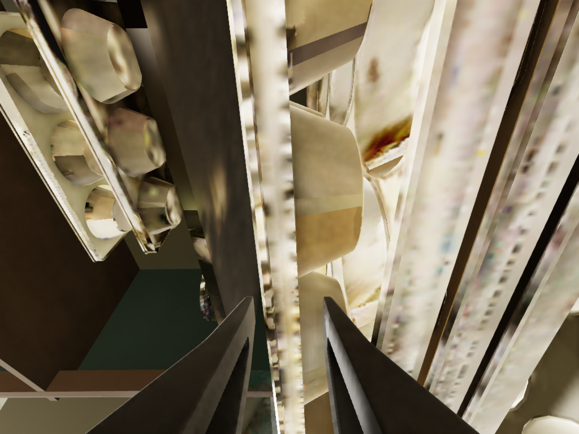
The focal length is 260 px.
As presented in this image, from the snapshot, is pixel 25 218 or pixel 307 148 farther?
pixel 25 218

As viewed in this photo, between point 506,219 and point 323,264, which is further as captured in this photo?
point 323,264

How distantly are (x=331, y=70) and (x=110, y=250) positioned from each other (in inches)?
15.09

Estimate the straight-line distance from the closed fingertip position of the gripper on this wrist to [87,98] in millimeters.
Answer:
250

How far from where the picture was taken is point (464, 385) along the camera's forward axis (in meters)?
0.087

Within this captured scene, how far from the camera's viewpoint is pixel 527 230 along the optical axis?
61 mm

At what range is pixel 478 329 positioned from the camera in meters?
0.075

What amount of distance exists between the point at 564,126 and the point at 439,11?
0.115ft

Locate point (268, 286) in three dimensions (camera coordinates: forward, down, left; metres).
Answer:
(0.074, 0.020, 0.006)

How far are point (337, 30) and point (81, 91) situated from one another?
241 mm

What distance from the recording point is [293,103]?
169 millimetres

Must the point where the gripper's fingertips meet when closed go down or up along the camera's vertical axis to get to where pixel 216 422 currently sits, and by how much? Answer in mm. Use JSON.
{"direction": "down", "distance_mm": 24}

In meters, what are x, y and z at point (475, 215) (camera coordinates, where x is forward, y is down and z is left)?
(0.074, -0.001, -0.053)

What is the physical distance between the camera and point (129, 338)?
83.2 centimetres

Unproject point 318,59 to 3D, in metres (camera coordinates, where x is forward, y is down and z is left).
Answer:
(0.079, -0.048, -0.009)

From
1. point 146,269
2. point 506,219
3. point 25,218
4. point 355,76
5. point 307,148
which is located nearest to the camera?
point 506,219

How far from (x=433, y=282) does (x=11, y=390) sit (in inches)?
41.30

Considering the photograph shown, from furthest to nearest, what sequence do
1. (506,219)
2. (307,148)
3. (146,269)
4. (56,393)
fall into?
(146,269) → (56,393) → (307,148) → (506,219)

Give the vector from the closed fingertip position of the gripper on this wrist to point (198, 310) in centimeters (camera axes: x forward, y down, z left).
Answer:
(80.6, 29.3, 32.2)

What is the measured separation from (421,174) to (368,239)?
0.344 feet

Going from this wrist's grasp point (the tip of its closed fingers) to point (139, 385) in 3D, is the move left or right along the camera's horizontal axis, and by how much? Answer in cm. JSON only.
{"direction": "left", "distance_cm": 38.6}

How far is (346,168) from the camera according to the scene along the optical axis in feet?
0.283

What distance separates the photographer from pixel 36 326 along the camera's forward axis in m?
0.639

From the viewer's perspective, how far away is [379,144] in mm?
118

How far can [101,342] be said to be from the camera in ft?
2.699

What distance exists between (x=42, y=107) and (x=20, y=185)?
52.5 cm

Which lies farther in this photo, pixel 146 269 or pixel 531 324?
pixel 146 269
